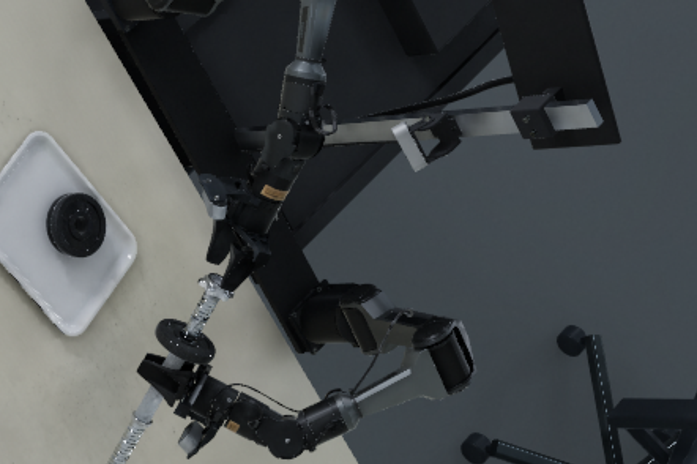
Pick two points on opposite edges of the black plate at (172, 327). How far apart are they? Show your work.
True size: about 9.2 cm
Edge pixels: (157, 325), (212, 359)
Size in the image = sqrt((212 - 157)^2 + (359 - 325)^2) = 65 px
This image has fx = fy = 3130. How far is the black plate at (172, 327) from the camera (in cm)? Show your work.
Distance = focal length * true size / size in the image = 3130 * 9.2 / 65 = 443.0 cm
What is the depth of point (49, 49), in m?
4.561
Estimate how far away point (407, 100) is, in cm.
505.6
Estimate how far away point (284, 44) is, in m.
4.869
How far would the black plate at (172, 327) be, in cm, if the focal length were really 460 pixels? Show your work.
Distance = focal length * true size / size in the image = 460 * 9.2 / 65 = 65.1 cm
